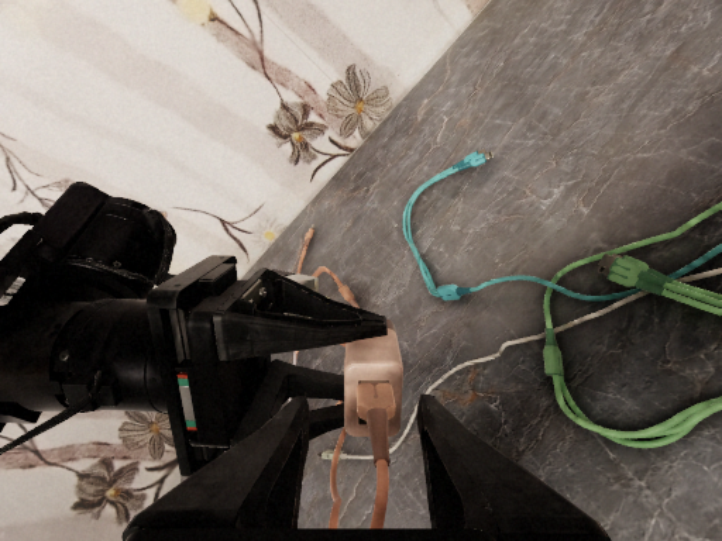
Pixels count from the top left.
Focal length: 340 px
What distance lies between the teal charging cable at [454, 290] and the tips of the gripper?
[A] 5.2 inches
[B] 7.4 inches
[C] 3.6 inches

[B] 7.4 inches

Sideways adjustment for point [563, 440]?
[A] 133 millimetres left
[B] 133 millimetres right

[B] 133 millimetres right

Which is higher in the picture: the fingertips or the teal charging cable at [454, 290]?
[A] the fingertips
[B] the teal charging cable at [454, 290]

[B] the teal charging cable at [454, 290]

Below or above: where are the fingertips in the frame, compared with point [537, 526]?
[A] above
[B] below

[A] above

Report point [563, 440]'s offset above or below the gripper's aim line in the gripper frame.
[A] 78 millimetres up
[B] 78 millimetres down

[B] 78 millimetres down

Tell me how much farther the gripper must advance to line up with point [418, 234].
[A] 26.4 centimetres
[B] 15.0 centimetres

[A] 26.4 centimetres

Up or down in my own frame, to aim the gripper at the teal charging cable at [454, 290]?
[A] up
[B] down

[B] down

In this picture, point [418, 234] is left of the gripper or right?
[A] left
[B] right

[B] right

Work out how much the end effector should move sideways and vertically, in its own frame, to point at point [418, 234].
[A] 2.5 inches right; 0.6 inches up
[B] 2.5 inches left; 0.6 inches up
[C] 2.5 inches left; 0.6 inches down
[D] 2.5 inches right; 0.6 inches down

[A] 2.5 inches right; 0.6 inches up

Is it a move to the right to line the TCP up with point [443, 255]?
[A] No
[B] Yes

[B] Yes

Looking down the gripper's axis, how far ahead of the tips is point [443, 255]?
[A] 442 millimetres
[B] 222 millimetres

[B] 222 millimetres

